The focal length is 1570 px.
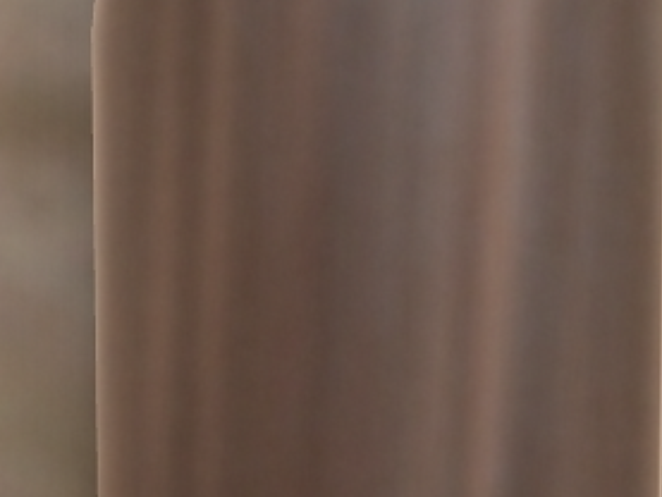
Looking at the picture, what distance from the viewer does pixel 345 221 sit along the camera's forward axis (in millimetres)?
90

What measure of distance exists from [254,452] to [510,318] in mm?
17

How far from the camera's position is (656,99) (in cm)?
9.7

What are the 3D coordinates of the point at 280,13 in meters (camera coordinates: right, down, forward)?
(-0.003, -0.013, 0.089)

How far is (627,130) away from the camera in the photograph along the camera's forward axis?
94mm

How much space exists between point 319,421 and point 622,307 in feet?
0.07

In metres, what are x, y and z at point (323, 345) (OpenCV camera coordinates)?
(0.000, 0.006, 0.091)

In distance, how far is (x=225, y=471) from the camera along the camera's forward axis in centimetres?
9.5

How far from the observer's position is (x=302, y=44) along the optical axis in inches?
3.50

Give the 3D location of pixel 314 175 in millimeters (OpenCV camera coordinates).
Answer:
(-1, -4, 90)

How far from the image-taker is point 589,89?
0.301 feet

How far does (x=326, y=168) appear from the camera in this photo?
90 mm

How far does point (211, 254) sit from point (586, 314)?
23 mm

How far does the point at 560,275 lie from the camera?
9.2cm

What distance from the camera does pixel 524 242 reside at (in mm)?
91

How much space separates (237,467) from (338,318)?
0.01 meters
